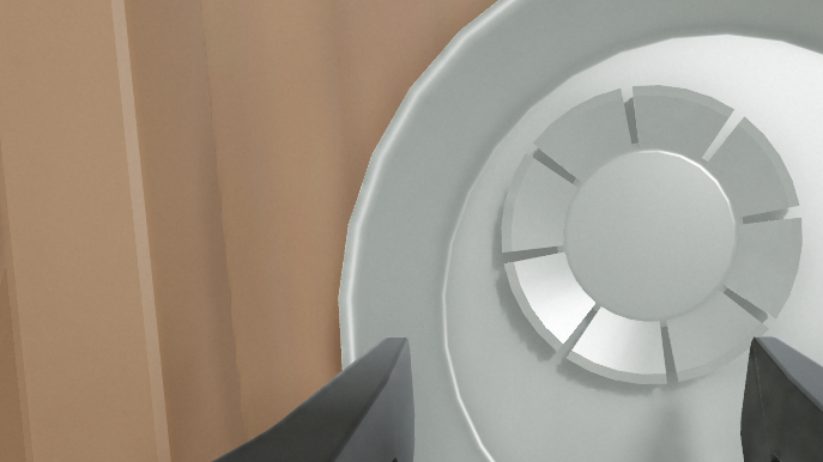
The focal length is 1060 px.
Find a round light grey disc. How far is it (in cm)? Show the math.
Position in the image: (672, 208)
Edge pixels: (545, 340), (758, 128)
Size in the image = sqrt((758 - 545)**2 + (340 - 128)**2) = 301 px
Actual size ~ 4.1 cm
Depth = focal length * actual size / size in the image = 1060 * 4.1 / 301 = 14.4 cm
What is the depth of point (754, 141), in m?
0.143
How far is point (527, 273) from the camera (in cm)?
14.7
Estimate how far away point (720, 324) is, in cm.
14.5
